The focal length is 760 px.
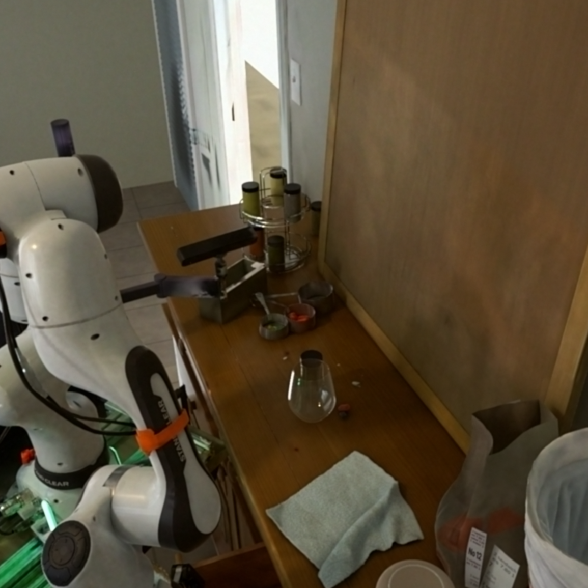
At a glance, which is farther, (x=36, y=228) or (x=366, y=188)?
(x=366, y=188)

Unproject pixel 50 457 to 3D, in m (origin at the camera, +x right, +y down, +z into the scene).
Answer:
(-0.392, 0.263, 1.231)

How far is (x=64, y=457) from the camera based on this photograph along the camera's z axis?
1.231 m

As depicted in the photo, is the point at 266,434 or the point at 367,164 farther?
the point at 367,164

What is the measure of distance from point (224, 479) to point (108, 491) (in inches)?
35.45

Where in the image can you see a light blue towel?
(375, 512)

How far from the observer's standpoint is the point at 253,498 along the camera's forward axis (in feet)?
4.264

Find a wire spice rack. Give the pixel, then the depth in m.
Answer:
(290, 260), 1.969 m

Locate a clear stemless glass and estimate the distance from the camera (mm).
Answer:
[313, 373], 1468 mm

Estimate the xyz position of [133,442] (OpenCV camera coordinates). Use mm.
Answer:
(-329, 305, 1565)

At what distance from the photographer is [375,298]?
163.5 cm

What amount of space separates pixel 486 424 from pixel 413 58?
665mm

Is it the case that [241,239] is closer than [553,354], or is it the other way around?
[553,354]

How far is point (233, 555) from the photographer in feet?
4.439

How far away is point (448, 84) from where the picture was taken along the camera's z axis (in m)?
1.254

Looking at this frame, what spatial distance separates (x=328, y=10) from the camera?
183.5 centimetres

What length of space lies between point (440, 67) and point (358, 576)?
2.731 feet

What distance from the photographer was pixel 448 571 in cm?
113.3

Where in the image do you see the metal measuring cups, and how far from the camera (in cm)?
[315, 299], 181.0 cm

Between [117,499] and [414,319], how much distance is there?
2.436 ft

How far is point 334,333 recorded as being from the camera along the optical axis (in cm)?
169.8
